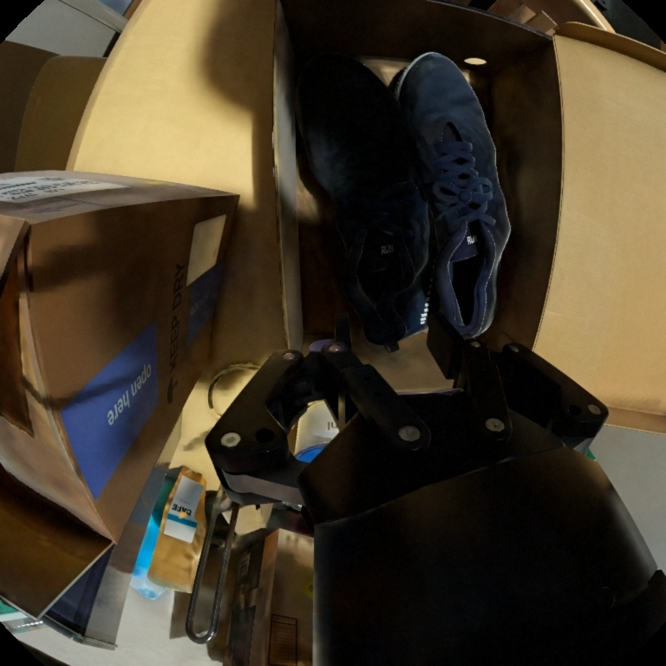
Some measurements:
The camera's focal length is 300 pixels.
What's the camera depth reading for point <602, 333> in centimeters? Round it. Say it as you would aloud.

twenty centimetres

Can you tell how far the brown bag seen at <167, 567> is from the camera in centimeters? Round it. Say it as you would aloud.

thirty centimetres

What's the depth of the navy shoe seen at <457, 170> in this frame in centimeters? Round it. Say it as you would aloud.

twenty-one centimetres

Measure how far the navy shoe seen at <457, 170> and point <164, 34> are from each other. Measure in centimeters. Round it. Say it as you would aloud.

thirty-seven centimetres

